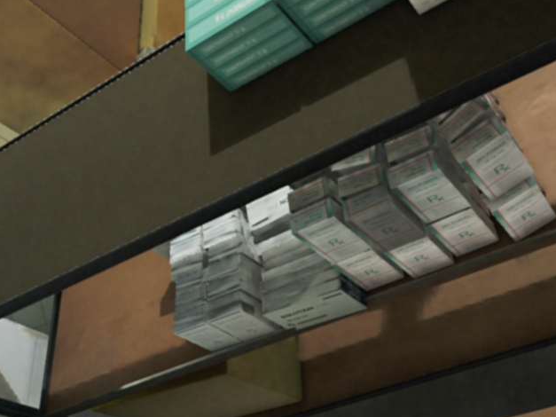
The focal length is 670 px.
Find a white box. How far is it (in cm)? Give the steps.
Location: (301, 302)
Opposite edges: (269, 318), (359, 291)
Span in pixels = sqrt((359 - 269)^2 + (318 - 291)^2) = 94 px
Real span ≈ 14.9 cm
Depth = focal length * real span / span in pixels = 670 * 14.9 / 94 = 106.2 cm
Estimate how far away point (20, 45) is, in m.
1.361
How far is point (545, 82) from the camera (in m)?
1.046
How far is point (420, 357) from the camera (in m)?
1.319
